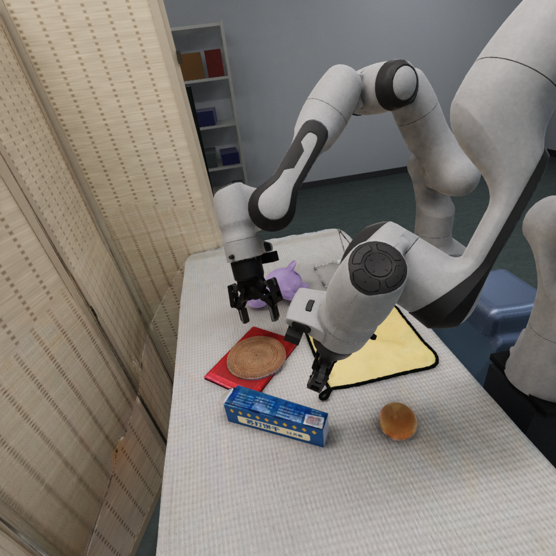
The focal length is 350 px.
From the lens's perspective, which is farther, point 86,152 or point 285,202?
point 86,152

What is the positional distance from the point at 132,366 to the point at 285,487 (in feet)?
2.740

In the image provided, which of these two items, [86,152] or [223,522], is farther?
[86,152]

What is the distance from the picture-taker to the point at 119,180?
52.64 inches

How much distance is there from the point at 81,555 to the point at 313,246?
1.233 meters

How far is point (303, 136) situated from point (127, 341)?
1005 mm

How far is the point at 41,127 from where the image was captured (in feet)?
3.651

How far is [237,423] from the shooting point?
762 mm

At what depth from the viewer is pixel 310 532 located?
57.1cm

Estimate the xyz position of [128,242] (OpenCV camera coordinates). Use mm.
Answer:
(-623, -146, 1453)

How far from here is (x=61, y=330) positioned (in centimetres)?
93.5

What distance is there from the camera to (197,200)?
4.688ft

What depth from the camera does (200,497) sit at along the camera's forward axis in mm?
637

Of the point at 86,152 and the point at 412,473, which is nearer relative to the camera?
the point at 412,473

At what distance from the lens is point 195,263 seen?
1443 mm

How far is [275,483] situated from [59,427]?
0.632 m

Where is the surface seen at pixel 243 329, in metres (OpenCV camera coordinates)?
(-0.102, 0.154, 1.036)
